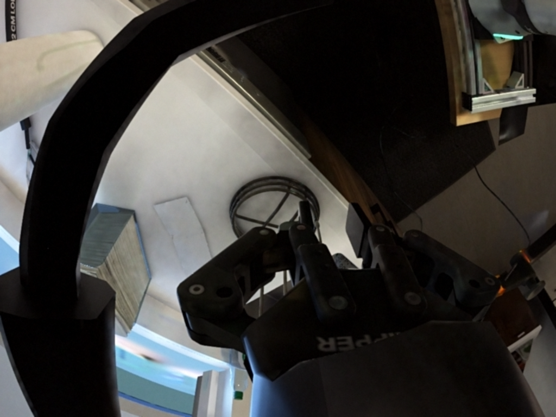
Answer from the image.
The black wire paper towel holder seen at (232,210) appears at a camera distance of 45.2 centimeters.
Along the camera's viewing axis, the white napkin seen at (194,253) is 54.7 centimeters out.
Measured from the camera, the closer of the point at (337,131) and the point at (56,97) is the point at (56,97).
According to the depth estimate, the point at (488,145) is 124.3 centimeters from the camera.
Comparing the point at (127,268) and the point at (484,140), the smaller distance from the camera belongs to the point at (127,268).
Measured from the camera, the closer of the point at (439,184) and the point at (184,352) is the point at (184,352).
